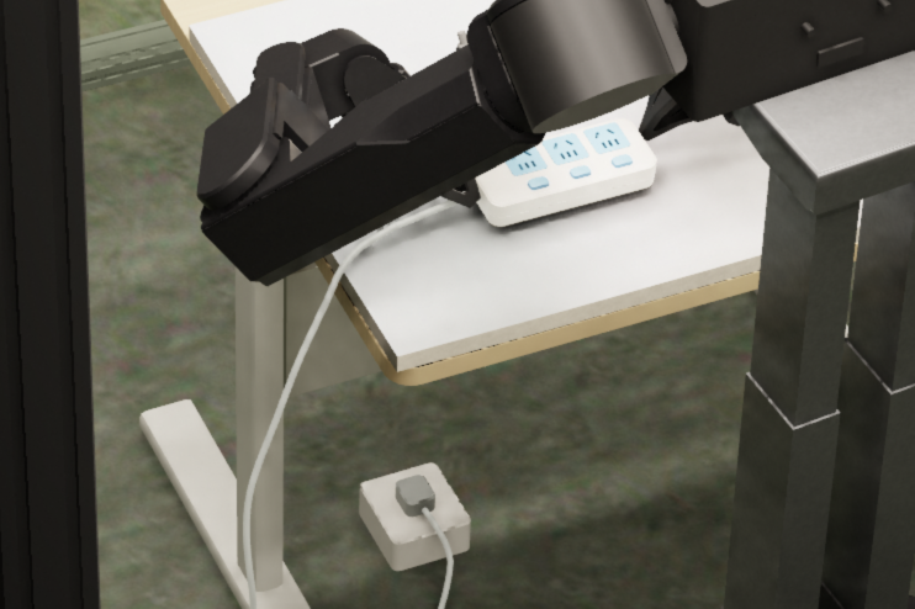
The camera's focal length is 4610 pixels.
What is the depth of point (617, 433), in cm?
500.6
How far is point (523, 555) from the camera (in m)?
4.869
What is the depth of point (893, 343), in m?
3.768
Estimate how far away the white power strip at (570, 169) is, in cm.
442.7
